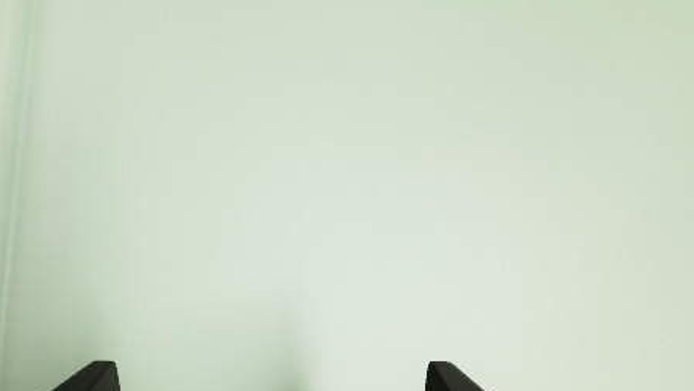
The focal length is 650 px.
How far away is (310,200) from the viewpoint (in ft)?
0.52

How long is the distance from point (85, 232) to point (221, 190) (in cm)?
3.4

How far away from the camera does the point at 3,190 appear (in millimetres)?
149

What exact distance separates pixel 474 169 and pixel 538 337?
1.71 inches

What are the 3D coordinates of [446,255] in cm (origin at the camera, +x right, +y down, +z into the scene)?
(2.4, 1.5, 16.0)

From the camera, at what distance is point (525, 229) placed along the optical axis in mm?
165

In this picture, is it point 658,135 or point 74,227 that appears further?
point 658,135

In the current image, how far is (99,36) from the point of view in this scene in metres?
0.16

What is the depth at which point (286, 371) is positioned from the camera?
14.8 cm

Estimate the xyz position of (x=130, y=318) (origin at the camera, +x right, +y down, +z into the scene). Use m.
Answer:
(-0.050, 0.029, 0.147)

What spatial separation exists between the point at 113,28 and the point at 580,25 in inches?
4.88

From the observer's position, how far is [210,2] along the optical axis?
17.0cm

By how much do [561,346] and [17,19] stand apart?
157mm

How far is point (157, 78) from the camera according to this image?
0.16 meters

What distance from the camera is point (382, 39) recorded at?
0.17 m

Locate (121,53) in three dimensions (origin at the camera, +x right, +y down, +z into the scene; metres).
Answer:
(-0.058, -0.036, 0.163)

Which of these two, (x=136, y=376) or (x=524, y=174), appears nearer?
(x=136, y=376)

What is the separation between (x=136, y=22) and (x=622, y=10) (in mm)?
130

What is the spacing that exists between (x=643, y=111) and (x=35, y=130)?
0.16 meters

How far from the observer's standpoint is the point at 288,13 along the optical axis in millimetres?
172
